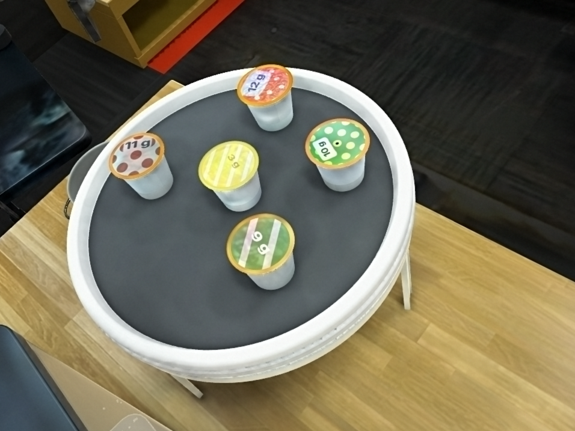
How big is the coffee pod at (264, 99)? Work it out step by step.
True size ≈ 5.8 cm
Edges: (264, 64), (264, 129)
Size in the image = 129 - 64 = 65 px
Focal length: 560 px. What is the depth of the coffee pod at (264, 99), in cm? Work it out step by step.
Distance from the camera = focal length · true size / size in the image = 560 · 5.8 / 65 = 50.0 cm
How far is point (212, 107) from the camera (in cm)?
56.1
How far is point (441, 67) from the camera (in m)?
1.78
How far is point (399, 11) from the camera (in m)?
1.97
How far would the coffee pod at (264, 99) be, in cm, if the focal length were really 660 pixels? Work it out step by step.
Distance from the camera = focal length · true size / size in the image = 660 · 5.8 / 65 = 58.9 cm
